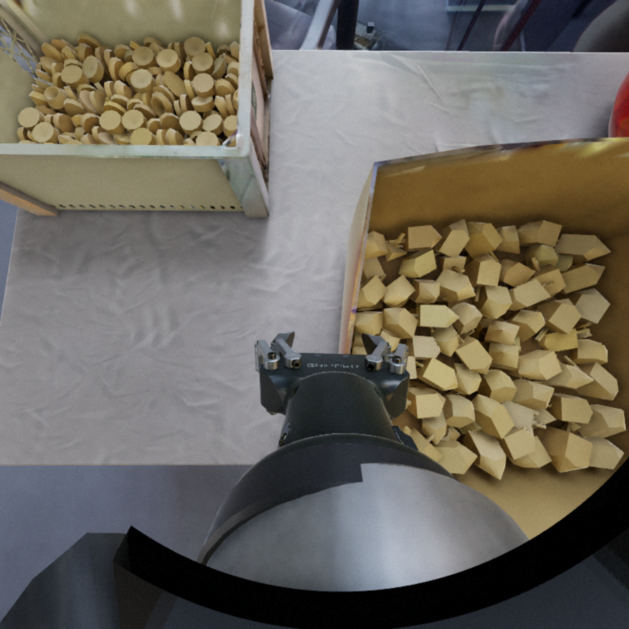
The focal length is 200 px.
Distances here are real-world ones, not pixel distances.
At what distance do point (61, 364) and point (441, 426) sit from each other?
2.089 ft

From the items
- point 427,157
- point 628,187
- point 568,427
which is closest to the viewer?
point 427,157

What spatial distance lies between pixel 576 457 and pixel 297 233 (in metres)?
0.511

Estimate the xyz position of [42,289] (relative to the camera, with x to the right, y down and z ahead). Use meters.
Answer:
(-0.505, -0.046, 0.368)

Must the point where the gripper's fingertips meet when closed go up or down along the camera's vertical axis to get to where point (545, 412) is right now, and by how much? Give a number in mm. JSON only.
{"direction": "down", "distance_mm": 114}

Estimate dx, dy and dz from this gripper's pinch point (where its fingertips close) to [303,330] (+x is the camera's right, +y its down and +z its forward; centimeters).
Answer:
(-3.6, 0.8, 12.1)

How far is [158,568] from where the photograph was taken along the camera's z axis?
0.034 feet

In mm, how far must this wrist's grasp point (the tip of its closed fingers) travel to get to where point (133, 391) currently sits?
374

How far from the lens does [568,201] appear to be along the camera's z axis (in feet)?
0.852

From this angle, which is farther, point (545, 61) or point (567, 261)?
point (545, 61)

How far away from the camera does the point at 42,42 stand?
0.368 m

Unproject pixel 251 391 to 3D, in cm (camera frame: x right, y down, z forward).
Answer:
(-11.1, 13.6, 35.1)

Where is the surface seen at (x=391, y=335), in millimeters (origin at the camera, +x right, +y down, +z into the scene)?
(110, 30, 282)

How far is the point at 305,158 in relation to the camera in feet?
1.276

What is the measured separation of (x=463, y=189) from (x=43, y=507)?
84.22 inches

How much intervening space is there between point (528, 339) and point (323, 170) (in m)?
0.445

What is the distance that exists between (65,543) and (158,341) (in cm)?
166.0

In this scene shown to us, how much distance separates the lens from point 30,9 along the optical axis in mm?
331

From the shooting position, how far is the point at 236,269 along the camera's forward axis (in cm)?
37.0

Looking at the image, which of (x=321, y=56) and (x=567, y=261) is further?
(x=321, y=56)

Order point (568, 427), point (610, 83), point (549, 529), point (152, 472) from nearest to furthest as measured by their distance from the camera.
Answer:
point (549, 529) → point (568, 427) → point (610, 83) → point (152, 472)

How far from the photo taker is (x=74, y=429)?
0.346 metres

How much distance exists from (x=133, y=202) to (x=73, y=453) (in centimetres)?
45.2

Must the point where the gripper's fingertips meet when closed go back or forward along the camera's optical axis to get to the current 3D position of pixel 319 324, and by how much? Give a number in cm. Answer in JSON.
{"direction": "forward", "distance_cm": 12.2}

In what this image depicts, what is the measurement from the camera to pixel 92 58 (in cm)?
35.0

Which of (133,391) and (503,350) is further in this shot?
(133,391)

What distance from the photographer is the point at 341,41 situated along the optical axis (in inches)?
29.76
